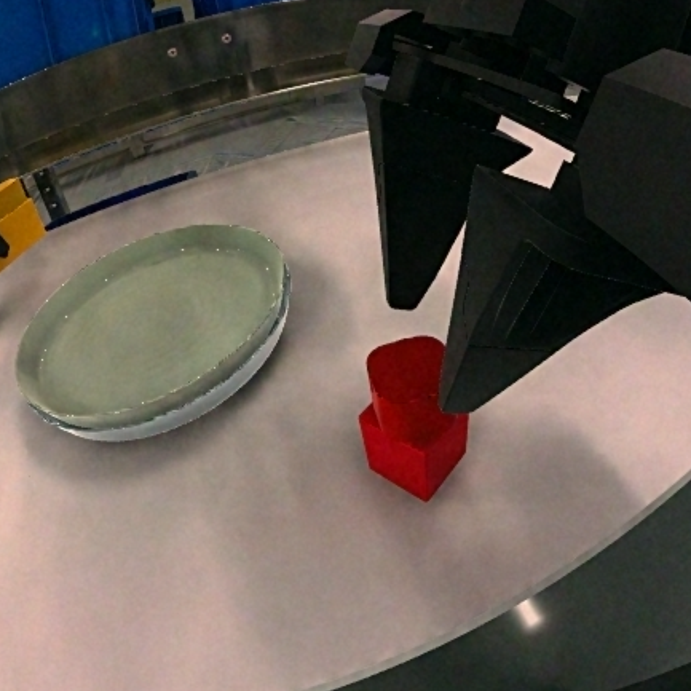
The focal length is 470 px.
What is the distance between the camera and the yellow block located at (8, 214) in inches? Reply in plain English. The depth is 12.1 in.
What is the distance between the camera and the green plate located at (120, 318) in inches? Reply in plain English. The depth is 11.2 in.
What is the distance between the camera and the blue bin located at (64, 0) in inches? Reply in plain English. The depth is 12.9 in.
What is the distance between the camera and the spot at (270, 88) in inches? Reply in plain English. The depth is 17.6 in.
